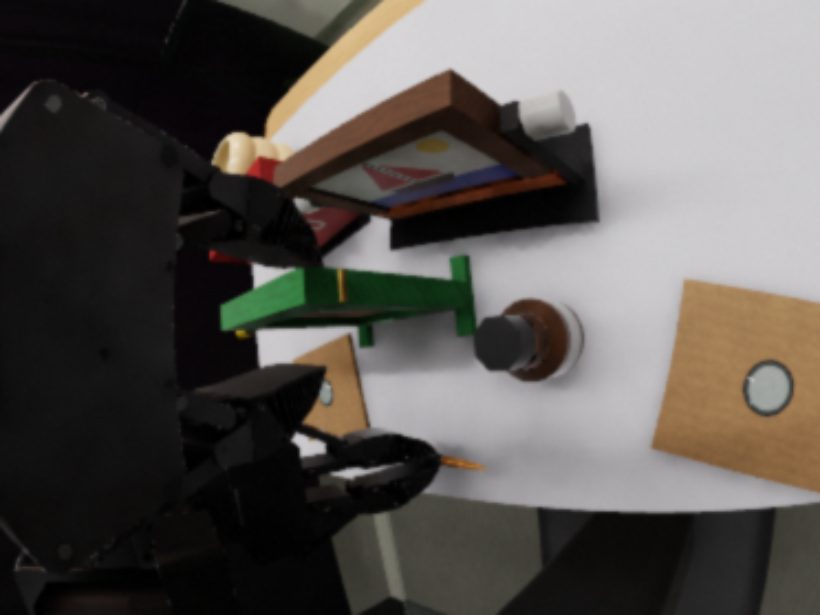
Quick one: is the stopper located at [499, 353] under 20 mm wide?
[A] No
[B] Yes
Answer: A
When you look at this photo, can you tell me which of the two, the wooden strip located at [455, 199] or the square wooden board located at [748, 353], is positioned farther away from the camera that took it?
[A] the wooden strip
[B] the square wooden board
Answer: A
From where this photo was taken, how far away is the stopper located at [499, 353]?
[A] 88 mm
[B] 213 mm
[C] 137 mm
Answer: B
camera to the round container located at [554, 331] distance pls
[A] 114 mm
[B] 226 mm
[C] 449 mm
[D] 889 mm
Answer: B
Give the 3D distance separating the wooden strip located at [455, 199] and the round container located at [554, 331].
[A] 60 mm
[B] 86 mm
[C] 124 mm
Answer: C
